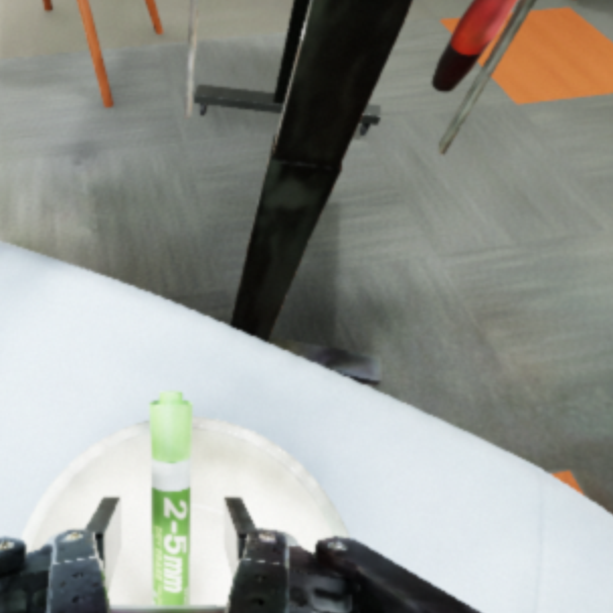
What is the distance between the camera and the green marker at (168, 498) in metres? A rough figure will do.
0.13 meters
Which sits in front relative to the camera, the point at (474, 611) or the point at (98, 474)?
the point at (474, 611)
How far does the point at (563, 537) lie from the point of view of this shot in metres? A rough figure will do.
0.22 meters
